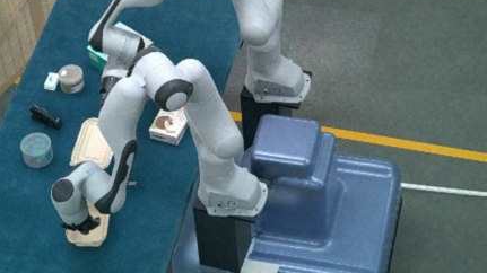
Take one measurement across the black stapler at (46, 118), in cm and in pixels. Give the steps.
Physical size ≈ 12.6 cm
Edges: (29, 109), (62, 126)
Apparent size = √((62 - 29)² + (126 - 109)²) = 37 px
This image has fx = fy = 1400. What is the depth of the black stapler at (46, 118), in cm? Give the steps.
Depth = focal length × physical size / apparent size = 1400 × 12.6 / 37 = 476.8 cm
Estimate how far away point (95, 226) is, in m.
4.293
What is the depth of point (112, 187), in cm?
405.9
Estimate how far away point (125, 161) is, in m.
4.023
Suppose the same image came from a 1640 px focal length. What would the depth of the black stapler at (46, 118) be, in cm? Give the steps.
Depth = focal length × physical size / apparent size = 1640 × 12.6 / 37 = 558.5 cm
